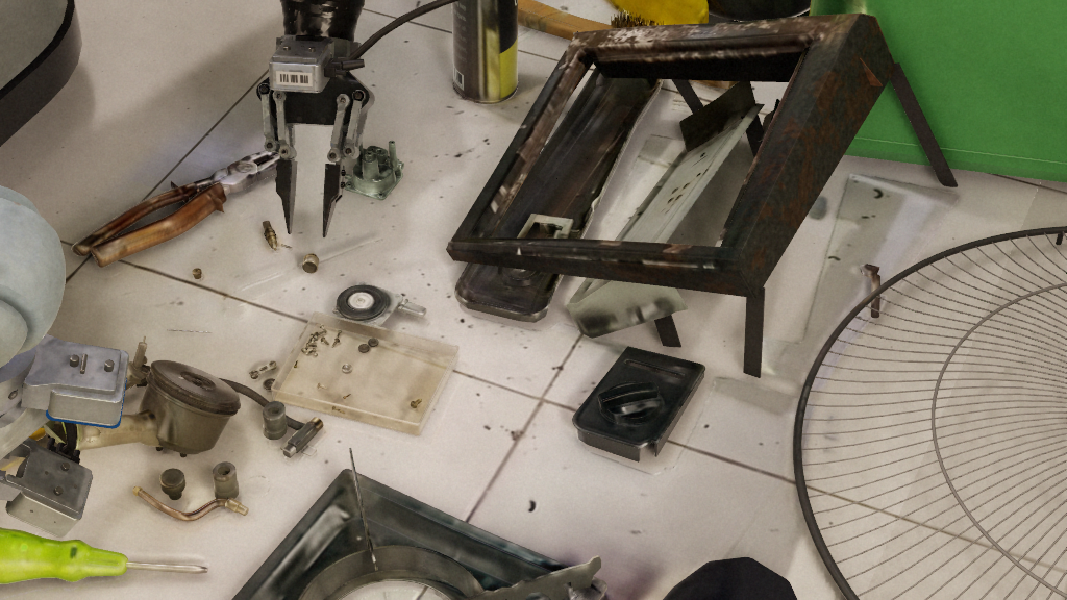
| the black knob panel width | 0.2 ft |
